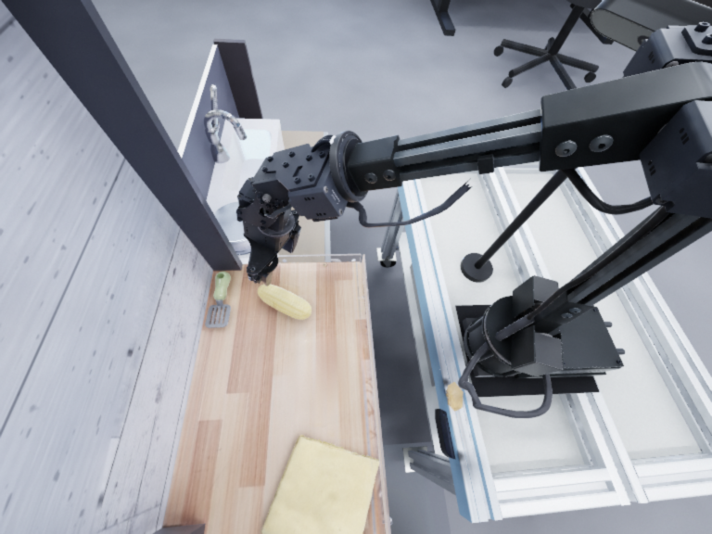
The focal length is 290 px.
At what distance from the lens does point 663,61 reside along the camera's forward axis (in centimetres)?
13.6

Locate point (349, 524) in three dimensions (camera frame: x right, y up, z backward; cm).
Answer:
(-0.8, -29.9, -33.7)

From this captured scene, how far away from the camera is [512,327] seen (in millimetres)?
349

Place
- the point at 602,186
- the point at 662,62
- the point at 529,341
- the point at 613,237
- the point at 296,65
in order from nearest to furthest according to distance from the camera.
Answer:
the point at 662,62, the point at 529,341, the point at 613,237, the point at 602,186, the point at 296,65

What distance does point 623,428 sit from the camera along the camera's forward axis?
1.477 ft

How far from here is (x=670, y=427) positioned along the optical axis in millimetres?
456

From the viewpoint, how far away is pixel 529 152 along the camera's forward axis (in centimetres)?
16.1

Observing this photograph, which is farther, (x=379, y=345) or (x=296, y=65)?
(x=296, y=65)

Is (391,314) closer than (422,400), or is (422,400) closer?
(422,400)

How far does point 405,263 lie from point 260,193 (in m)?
0.708

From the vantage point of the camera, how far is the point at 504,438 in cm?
43.3

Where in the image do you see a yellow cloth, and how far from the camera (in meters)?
(325, 477), 0.359 meters

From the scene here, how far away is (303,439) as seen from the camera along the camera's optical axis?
1.208 feet

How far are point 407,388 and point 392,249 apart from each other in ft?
1.473

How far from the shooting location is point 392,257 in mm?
1028

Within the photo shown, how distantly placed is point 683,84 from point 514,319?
300mm

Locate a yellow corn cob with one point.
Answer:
[303, 308]

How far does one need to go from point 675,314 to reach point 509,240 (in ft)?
3.503

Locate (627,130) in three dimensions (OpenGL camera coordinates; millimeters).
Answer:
(125, 63, -134)
